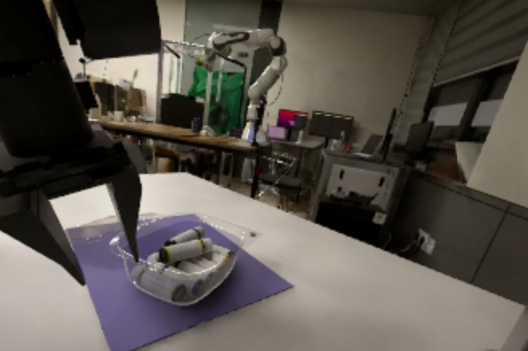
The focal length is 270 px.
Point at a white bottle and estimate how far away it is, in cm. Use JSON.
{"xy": [177, 255], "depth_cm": 37.7}
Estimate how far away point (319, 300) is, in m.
0.399
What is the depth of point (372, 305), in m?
0.408
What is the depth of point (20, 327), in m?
0.276
